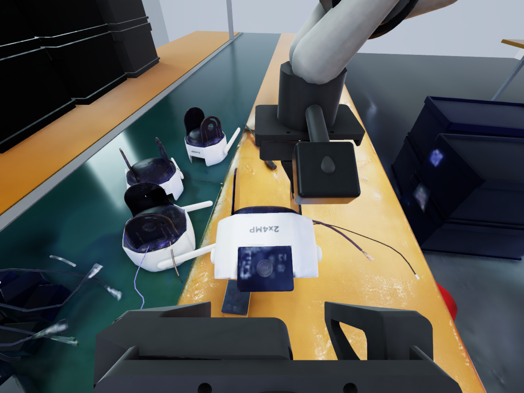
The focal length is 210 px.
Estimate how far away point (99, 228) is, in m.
0.49
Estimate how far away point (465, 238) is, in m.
1.14
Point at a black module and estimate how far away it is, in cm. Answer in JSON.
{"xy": [263, 262], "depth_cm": 20.5}
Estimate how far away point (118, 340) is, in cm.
7.6
